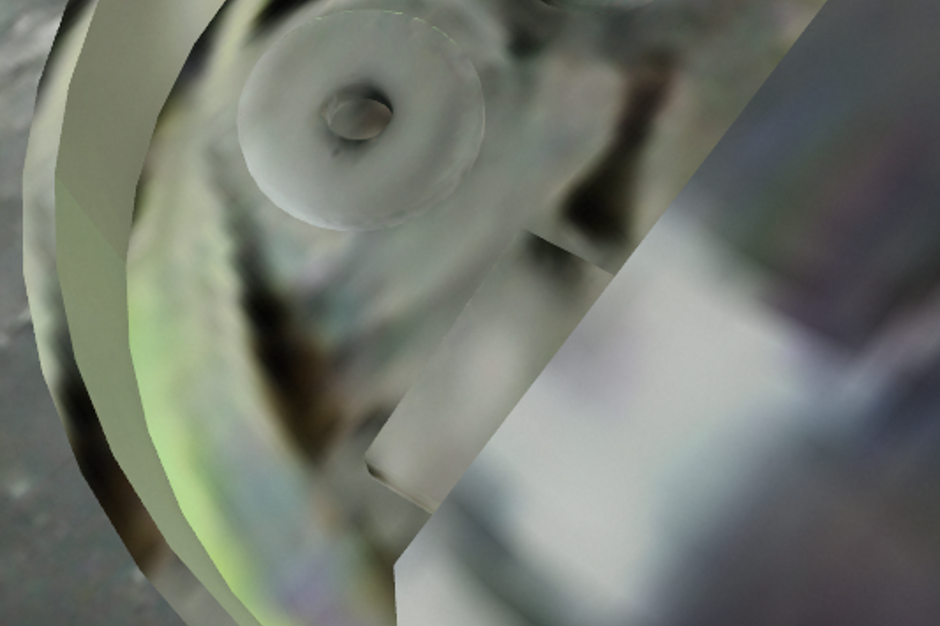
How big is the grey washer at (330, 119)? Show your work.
Actual size ≈ 5.2 cm
Edge pixels: (236, 119), (484, 119)
Size in the image = 484 − 236 = 248 px
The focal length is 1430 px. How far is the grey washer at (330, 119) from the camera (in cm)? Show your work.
Distance = focal length × actual size ÷ size in the image = 1430 × 5.2 ÷ 248 = 30.0 cm
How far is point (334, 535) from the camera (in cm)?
26.8
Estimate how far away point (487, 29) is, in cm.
31.1
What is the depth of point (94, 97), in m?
0.28
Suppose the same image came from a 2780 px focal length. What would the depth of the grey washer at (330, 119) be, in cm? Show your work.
Distance = focal length × actual size ÷ size in the image = 2780 × 5.2 ÷ 248 = 58.3 cm
